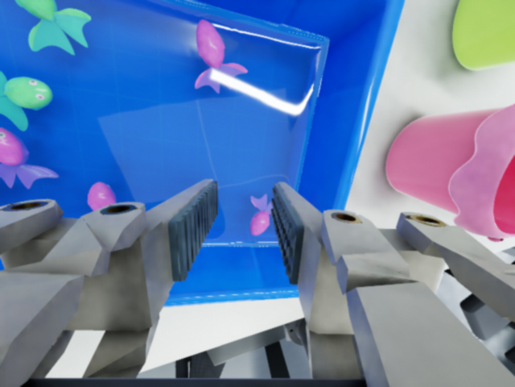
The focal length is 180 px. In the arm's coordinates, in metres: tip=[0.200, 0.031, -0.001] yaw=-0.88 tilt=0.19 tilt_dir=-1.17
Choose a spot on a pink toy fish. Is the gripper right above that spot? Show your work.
Pink toy fish: at (256, 226)
Spot straight below the gripper: (235, 176)
Gap right in the picture: about 0.018 m
Gap up in the picture: about -0.044 m
Picture right, in the arm's axes = (cos(yaw), sin(yaw)) = (cos(-0.88), sin(-0.88)) = (0.637, -0.771)
Picture up, in the arm's axes = (-sin(yaw), cos(yaw)) = (0.771, 0.637)
Move = gap right * picture right + gap up * picture up = 0.018 * (0.637, -0.771) + (-0.044) * (0.771, 0.637) = (-0.022, -0.042) m
Target = tip + move = (0.200, 0.031) + (-0.022, -0.042) = (0.178, -0.011) m
Distance to move = sqrt((-0.022)^2 + (-0.042)^2) = 0.047 m
Lined up (within 0.02 m)? 0.047 >= 0.02, so no
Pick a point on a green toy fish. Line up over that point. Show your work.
Green toy fish: at (42, 10)
Spot straight below the gripper: (235, 176)
Gap right in the picture: about -0.103 m
Gap up in the picture: about 0.092 m
Picture right, in the arm's axes = (cos(yaw), sin(yaw)) = (cos(-0.88), sin(-0.88)) = (0.637, -0.771)
Picture up, in the arm's axes = (-sin(yaw), cos(yaw)) = (0.771, 0.637)
Move = gap right * picture right + gap up * picture up = -0.103 * (0.637, -0.771) + 0.092 * (0.771, 0.637) = (0.005, 0.138) m
Target = tip + move = (0.200, 0.031) + (0.005, 0.138) = (0.205, 0.169) m
Distance to move = sqrt(0.005^2 + 0.138^2) = 0.138 m
Lined up before the move (within 0.02 m)? 0.138 >= 0.02, so no
